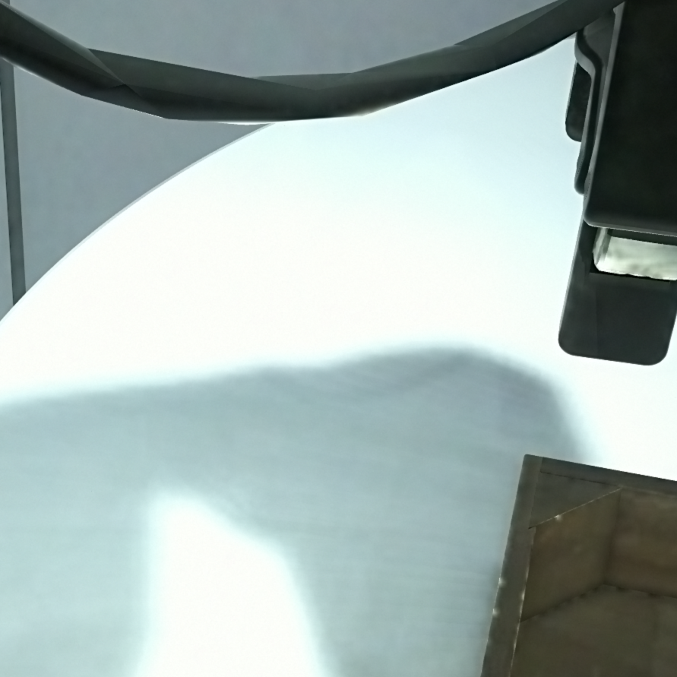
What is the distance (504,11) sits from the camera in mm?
1334

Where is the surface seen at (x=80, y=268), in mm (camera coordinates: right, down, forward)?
(-118, -32, 822)

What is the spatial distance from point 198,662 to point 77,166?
2.651ft

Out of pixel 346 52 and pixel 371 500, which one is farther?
pixel 346 52

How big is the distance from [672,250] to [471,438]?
1.353 feet

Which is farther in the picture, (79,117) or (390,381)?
(79,117)

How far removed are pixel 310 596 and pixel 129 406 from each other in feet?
0.426

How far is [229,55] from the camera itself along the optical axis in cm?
133.9

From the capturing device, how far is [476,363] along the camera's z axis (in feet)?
2.569

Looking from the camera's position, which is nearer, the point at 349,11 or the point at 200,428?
the point at 200,428

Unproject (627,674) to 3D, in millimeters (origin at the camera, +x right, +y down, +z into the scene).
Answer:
(101, 117, 635)

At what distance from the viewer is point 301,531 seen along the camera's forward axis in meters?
0.691

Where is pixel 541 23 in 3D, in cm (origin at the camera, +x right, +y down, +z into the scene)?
(2.5, -3.9, 22.4)

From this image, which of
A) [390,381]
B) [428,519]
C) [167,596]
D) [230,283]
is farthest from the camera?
[230,283]

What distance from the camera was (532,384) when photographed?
30.45 inches

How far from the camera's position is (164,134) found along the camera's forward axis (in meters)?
1.376

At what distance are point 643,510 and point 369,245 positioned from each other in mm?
250

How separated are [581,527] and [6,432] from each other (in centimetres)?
23.9

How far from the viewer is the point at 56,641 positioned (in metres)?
0.637

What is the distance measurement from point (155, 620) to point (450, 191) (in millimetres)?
326

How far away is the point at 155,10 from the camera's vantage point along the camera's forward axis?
131.2 cm

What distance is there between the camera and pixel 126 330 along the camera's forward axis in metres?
0.787

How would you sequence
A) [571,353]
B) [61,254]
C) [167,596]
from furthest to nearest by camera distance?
[61,254]
[167,596]
[571,353]
